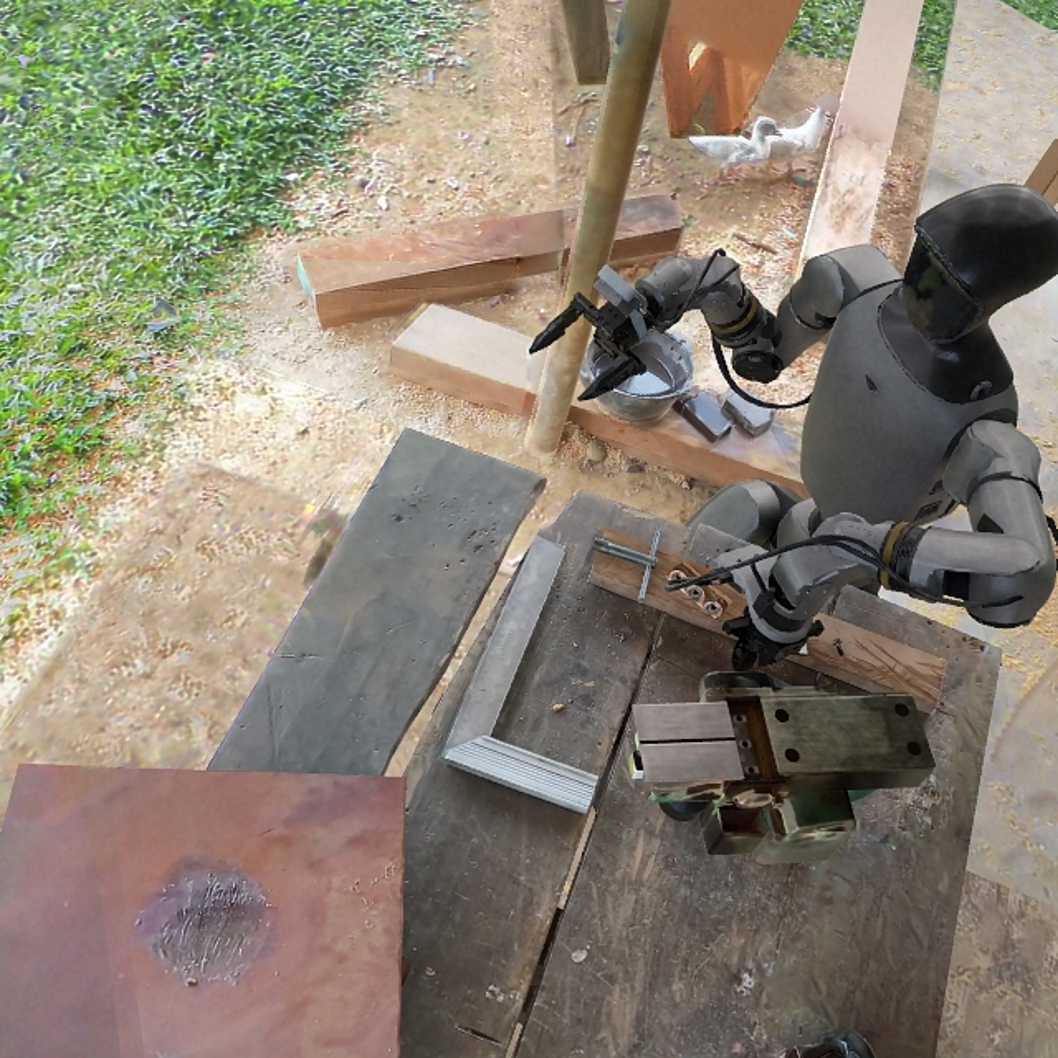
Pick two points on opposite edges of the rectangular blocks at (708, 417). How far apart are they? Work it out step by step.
Actual size ~ 10.0 cm
Opposite edges: (689, 400), (724, 431)
Size in the image = sqrt((724 - 689)**2 + (431 - 400)**2) = 47 px
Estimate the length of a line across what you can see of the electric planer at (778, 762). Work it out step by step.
Actual size ~ 17.0 cm
Opposite edges: (764, 864), (790, 686)
Size in the image = sqrt((790 - 764)**2 + (864 - 686)**2) = 180 px
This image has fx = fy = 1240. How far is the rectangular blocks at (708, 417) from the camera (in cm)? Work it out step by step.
Depth = focal length * actual size / size in the image = 1240 * 10.0 / 47 = 263.8 cm
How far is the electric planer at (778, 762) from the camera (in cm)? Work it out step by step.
Depth = focal length * actual size / size in the image = 1240 * 17.0 / 180 = 117.1 cm
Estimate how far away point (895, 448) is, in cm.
130.0
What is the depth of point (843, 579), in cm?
116.5
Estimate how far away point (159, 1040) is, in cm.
99.8
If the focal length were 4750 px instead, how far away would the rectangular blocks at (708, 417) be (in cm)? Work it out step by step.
Depth = focal length * actual size / size in the image = 4750 * 10.0 / 47 = 1010.6 cm
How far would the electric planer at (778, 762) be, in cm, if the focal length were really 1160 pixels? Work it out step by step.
Depth = focal length * actual size / size in the image = 1160 * 17.0 / 180 = 109.6 cm
